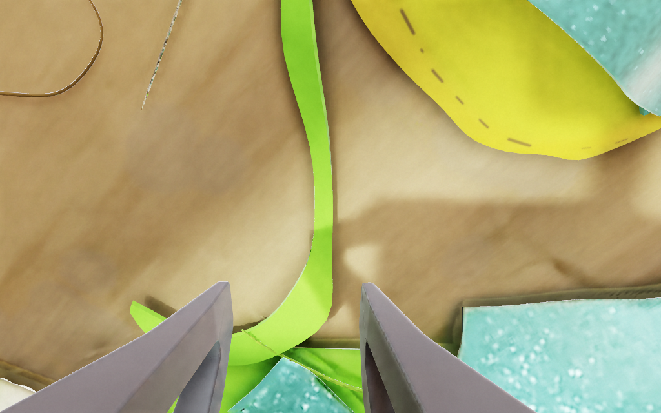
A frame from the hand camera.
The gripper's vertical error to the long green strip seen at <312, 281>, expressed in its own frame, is 0.7 inches down.
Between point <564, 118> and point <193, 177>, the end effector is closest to point <193, 177>.
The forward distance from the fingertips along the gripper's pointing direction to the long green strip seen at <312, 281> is 1.2 inches.
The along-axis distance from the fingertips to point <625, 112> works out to 1.3 inches.
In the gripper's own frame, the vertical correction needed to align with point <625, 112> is 1.6 inches up.
